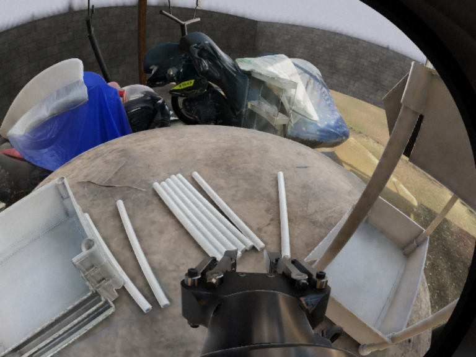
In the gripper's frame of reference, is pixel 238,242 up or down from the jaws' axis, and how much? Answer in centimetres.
The up/down move of the end effector in its own frame that lines it up with pixel 238,242 is 1.9 cm down.
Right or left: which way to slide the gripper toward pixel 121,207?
The answer is left.
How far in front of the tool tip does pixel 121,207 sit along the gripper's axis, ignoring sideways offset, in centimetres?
About 12.9 cm, forward only.
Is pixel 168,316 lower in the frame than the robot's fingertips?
Yes.
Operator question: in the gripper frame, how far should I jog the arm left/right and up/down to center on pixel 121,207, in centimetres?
You'd move 25.2 cm to the left and 3.1 cm up.
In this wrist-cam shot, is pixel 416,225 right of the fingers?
Yes
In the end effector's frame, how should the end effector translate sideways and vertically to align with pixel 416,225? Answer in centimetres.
The in-plane displacement from the gripper axis to pixel 416,225 amounts to 35.5 cm to the right and 1.1 cm down.
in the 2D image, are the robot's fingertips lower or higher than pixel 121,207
The robot's fingertips are lower in the 2D image.
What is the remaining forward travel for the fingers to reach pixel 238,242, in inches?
Pixel 238,242: 4.5 in.
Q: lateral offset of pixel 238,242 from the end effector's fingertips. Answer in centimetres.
That's 1.8 cm to the left.
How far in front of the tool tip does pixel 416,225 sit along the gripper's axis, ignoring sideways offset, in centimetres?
Something like 9.8 cm.
